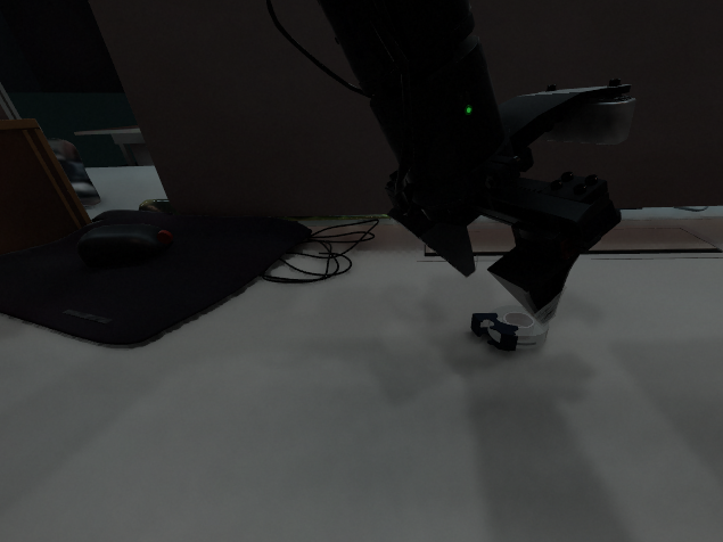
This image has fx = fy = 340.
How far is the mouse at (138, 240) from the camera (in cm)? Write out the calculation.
Real size ≈ 12.3 cm
Edges: (77, 250), (172, 236)
Size in the image = sqrt((172 - 77)^2 + (250 - 236)^2) = 96 px
Depth = focal length * real size / size in the image = 340 * 12.3 / 96 = 43.6 cm
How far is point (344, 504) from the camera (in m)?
0.178
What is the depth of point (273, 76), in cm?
45.8
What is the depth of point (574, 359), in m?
0.267
